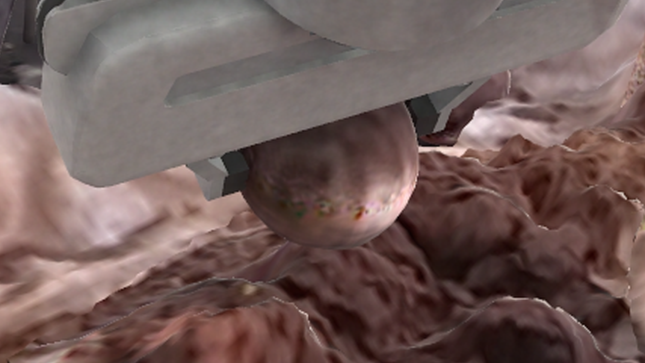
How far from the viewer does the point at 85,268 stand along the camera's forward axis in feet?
2.032

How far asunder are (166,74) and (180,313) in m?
0.143

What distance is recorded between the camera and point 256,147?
1.599ft

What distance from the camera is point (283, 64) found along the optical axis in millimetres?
424

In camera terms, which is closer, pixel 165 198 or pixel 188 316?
pixel 188 316

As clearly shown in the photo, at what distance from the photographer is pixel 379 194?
48.7cm

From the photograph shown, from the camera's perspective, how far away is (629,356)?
53.1 centimetres

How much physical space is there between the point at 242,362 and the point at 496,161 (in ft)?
0.660

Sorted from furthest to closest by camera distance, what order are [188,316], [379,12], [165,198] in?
[165,198] > [188,316] > [379,12]

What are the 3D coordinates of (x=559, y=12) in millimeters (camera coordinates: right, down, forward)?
(80, -57, 464)

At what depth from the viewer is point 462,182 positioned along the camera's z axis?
23.95 inches

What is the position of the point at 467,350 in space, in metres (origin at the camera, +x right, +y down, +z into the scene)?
(0.055, 0.064, 0.520)

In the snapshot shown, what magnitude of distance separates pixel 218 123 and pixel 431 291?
17.4cm

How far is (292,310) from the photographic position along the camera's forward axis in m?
0.497

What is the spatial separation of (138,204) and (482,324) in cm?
21.6

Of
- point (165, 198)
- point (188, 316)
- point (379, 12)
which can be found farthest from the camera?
point (165, 198)

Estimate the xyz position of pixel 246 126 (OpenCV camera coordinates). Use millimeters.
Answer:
(-24, -18, 441)

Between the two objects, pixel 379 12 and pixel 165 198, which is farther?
pixel 165 198

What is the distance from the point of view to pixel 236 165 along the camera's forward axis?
1.597 feet

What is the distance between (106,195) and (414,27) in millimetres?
314

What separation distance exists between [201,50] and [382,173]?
0.111 meters

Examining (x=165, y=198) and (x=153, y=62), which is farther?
(x=165, y=198)

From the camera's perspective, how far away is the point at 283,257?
57.6 centimetres
